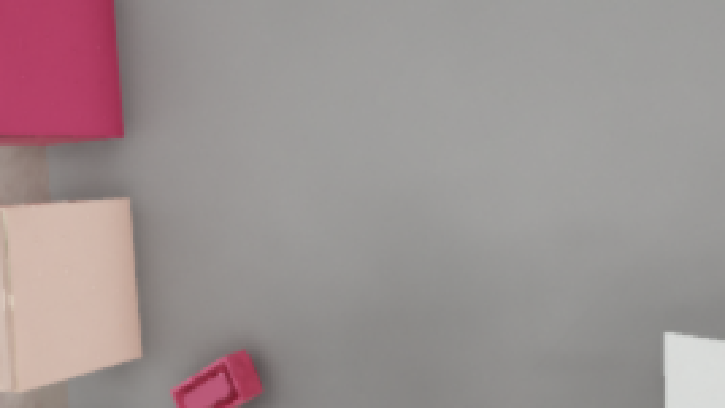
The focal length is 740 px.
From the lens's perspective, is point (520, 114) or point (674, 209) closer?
point (674, 209)

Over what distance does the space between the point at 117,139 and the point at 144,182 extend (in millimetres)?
22

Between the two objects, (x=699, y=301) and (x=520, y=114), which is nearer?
(x=699, y=301)

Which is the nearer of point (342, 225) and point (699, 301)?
point (699, 301)

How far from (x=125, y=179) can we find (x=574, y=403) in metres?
0.191

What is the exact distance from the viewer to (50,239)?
0.273m

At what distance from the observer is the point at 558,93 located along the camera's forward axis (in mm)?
192

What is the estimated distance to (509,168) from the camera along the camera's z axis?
0.203 m

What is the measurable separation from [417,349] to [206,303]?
9.0cm

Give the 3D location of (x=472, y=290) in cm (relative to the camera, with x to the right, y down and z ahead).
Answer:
(3.2, 2.5, 21.3)

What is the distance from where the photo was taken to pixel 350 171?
0.772 ft

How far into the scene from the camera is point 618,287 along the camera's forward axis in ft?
0.612

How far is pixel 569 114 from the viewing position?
7.52 inches

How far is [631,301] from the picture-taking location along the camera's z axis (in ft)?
0.606

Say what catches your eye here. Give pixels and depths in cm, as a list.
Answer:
- peach box (17, 314): 26.4 cm
- small red brick (231, 371): 25.7 cm

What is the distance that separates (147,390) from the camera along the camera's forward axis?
301 mm

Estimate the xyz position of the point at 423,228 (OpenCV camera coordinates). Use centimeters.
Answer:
(1.9, 0.7, 22.1)

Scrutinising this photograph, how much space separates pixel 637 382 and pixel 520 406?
0.035 meters
